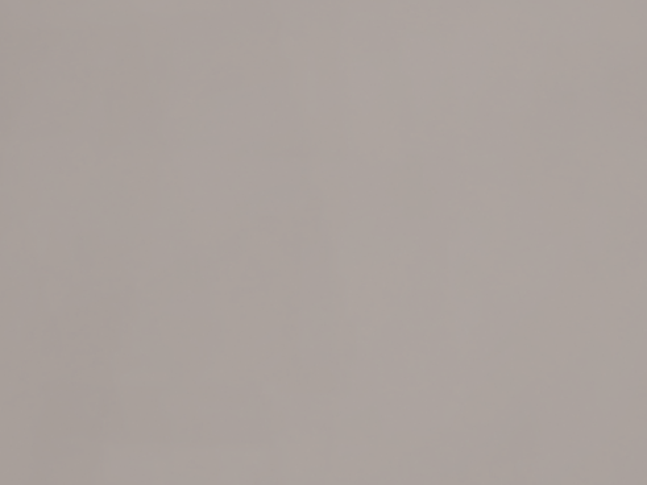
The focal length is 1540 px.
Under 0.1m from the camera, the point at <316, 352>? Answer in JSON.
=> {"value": false}
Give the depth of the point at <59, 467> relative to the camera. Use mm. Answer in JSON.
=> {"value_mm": 289}
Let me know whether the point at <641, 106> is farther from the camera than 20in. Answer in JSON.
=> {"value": false}
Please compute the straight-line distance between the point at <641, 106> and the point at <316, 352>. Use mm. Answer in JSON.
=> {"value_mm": 97}
